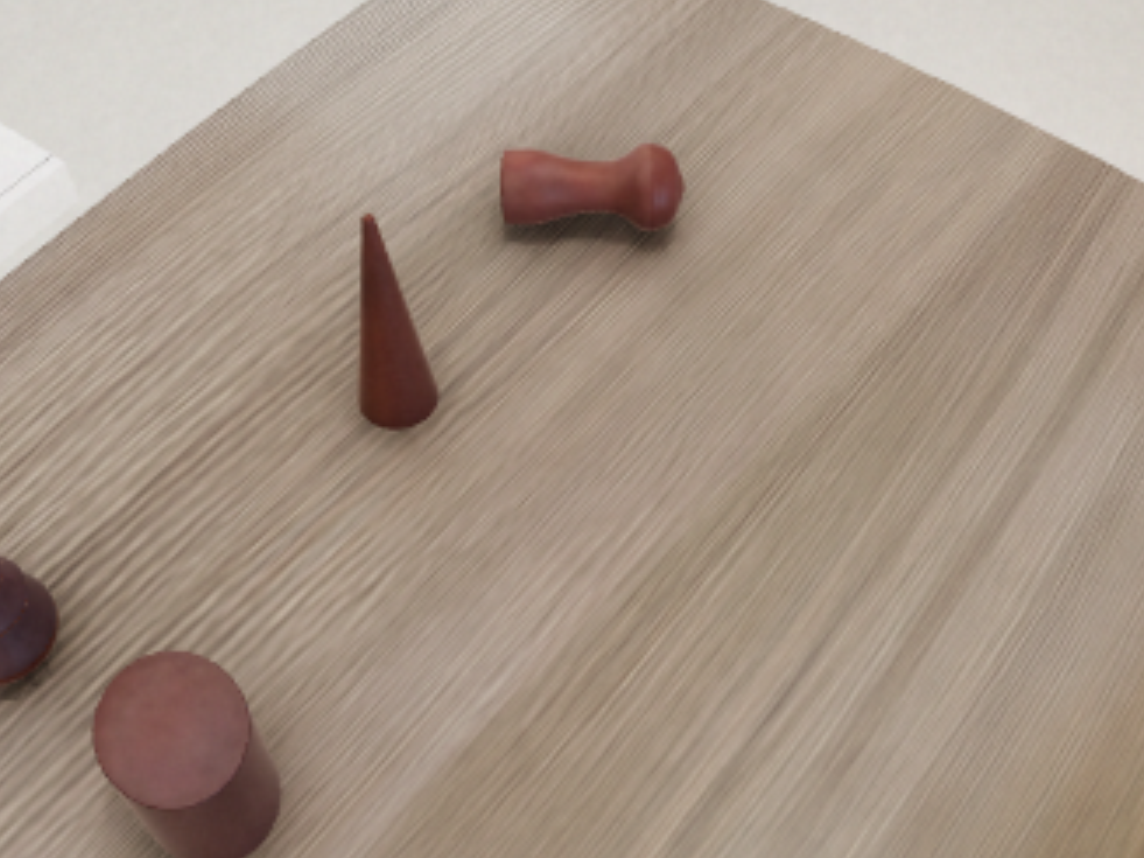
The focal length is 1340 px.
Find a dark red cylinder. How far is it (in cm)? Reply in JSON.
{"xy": [218, 772], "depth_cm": 29.1}
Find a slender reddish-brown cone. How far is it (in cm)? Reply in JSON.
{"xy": [400, 379], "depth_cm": 37.3}
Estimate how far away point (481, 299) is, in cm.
41.2
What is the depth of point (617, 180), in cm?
40.6
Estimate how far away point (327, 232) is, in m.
0.435
